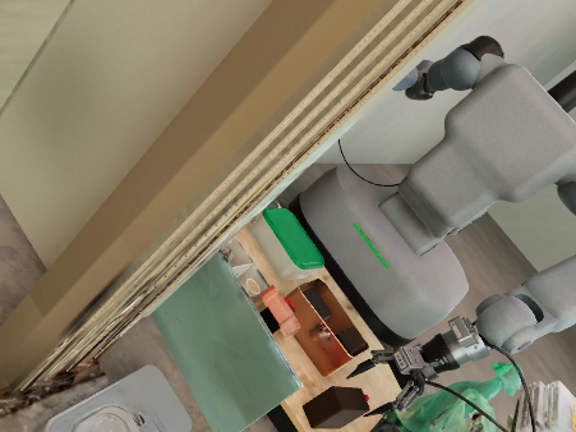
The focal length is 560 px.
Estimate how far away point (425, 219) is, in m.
1.580
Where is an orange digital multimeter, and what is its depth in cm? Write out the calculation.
Position in the image: (289, 322)
Opposite edges: (263, 290), (290, 336)
Apparent size = √((290 − 263)² + (336 − 290)²) = 53 px
True size ≈ 9.7 cm
Distance = focal length × true size / apparent size = 560 × 9.7 / 53 = 102.5 cm
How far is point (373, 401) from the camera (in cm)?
128.2
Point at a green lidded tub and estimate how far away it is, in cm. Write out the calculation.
Position in the image: (285, 270)
Opposite edges: (251, 226), (303, 277)
Apparent size = √((303 − 251)² + (277 − 226)²) = 73 px
True size ≈ 17.8 cm
Distance = focal length × true size / apparent size = 560 × 17.8 / 73 = 136.5 cm
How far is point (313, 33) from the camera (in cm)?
55.5
